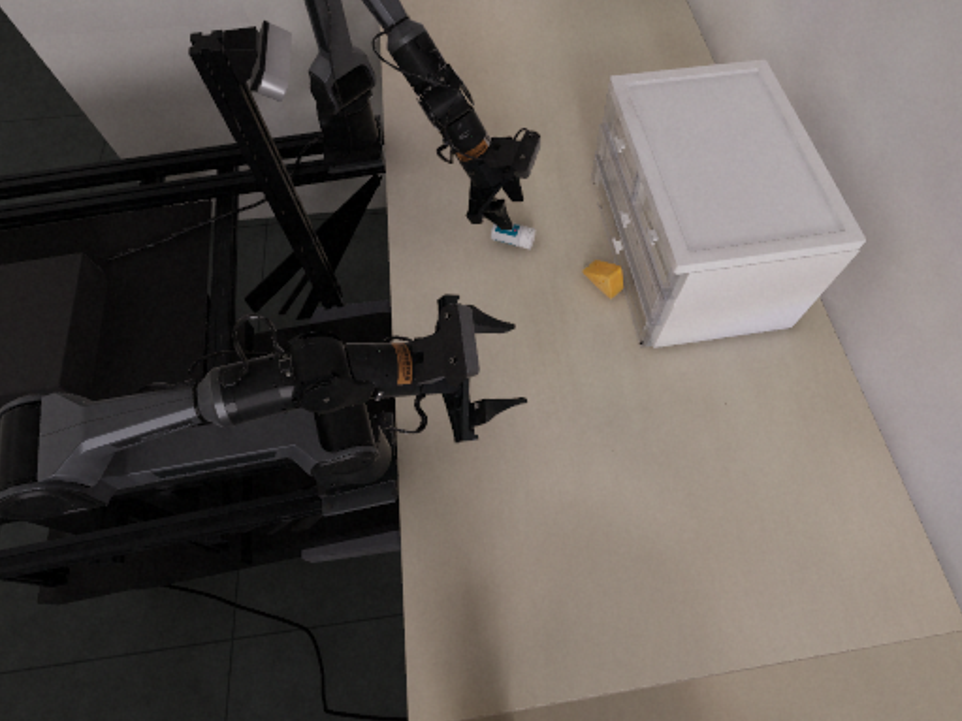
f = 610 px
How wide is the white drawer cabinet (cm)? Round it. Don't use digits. thirty-four centimetres
